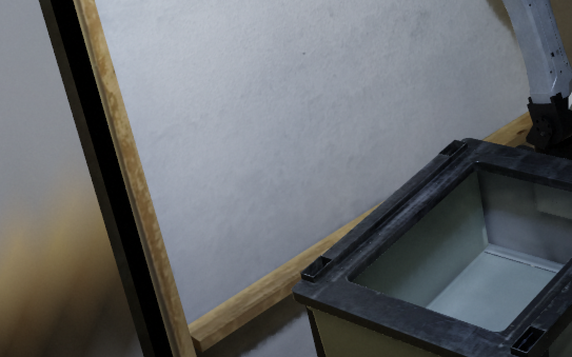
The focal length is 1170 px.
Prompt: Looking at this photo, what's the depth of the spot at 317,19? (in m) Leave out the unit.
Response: 1.68

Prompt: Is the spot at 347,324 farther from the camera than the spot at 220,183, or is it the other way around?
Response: spot at 220,183

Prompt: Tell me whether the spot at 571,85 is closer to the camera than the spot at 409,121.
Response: Yes.

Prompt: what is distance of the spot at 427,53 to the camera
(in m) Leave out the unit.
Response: 1.84

